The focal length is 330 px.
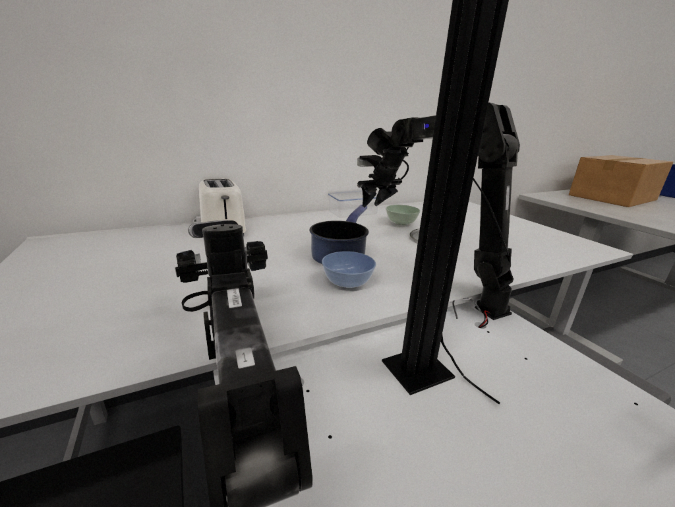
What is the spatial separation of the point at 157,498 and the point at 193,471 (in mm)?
590

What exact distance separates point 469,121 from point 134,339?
66.0 cm

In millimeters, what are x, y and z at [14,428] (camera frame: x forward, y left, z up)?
(1210, 1200, -651)

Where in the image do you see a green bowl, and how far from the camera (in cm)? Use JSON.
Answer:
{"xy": [396, 214], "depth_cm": 123.4}

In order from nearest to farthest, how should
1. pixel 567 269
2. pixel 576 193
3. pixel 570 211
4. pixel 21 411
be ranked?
1. pixel 21 411
2. pixel 567 269
3. pixel 570 211
4. pixel 576 193

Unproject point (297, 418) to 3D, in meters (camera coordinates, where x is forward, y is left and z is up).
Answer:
(0.282, 0.034, -0.143)

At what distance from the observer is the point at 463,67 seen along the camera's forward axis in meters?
0.388

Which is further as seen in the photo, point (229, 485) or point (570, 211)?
point (570, 211)

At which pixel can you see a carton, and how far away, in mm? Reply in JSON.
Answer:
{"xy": [650, 178], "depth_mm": 1729}

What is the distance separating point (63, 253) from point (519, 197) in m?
2.138

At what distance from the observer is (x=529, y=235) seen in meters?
1.227

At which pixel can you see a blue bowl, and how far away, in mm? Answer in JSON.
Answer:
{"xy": [335, 267], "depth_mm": 860}

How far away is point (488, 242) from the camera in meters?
0.738

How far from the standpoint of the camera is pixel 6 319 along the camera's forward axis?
64.0cm

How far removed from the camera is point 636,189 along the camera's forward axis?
66.17 inches

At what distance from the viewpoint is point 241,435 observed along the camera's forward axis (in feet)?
0.955

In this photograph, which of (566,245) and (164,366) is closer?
(164,366)

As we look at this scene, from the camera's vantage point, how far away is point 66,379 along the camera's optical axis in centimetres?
50.7

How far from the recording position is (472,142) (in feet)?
1.461

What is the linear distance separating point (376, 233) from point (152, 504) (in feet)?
3.045
